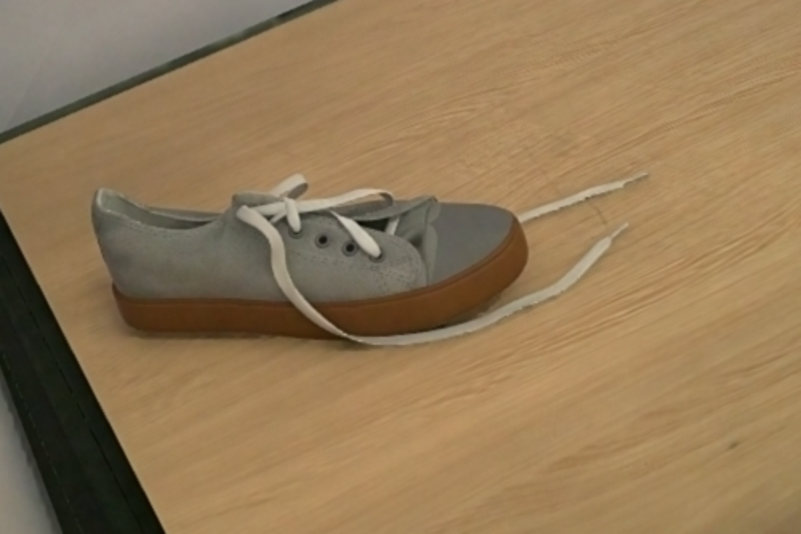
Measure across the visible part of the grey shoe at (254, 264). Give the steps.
Physical span ≈ 24.4 cm
Endpoints: (105, 263), (525, 266)
Span in the image = √((525 − 105)² + (266 − 263)²) = 420 px
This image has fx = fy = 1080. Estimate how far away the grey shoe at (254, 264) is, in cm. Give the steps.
Depth = focal length × physical span / span in the image = 1080 × 24.4 / 420 = 62.7 cm
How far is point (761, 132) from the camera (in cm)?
68.5
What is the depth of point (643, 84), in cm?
75.5
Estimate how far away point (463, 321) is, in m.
0.616
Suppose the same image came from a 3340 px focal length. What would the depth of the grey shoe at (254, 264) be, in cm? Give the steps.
Depth = focal length × physical span / span in the image = 3340 × 24.4 / 420 = 194.0 cm
